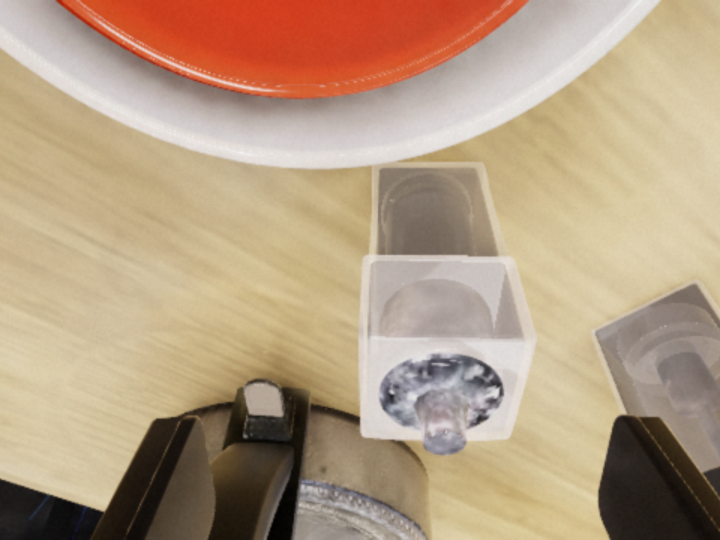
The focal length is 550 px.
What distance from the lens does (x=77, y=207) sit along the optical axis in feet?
0.63

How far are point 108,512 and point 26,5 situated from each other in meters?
0.10

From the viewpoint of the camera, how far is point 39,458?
0.30 meters

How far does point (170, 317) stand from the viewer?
0.23 m

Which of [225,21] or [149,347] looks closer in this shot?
[225,21]

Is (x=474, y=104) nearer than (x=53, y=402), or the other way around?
(x=474, y=104)

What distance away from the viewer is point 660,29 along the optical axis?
148mm

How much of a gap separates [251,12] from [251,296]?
0.12 metres

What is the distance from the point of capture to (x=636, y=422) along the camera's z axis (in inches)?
3.34

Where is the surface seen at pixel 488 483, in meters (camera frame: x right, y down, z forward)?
(0.070, 0.116, 0.299)

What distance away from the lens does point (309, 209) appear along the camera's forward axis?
189mm

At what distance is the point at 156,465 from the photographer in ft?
0.26

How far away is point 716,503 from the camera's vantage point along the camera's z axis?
71 mm

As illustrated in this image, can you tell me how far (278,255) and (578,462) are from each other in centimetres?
19.4

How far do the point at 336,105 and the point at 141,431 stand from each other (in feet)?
0.71

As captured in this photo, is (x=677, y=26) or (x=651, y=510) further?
(x=677, y=26)

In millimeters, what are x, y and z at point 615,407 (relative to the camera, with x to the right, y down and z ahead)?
(118, 63, 253)

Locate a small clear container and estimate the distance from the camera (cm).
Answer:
[471, 350], 11.6 cm
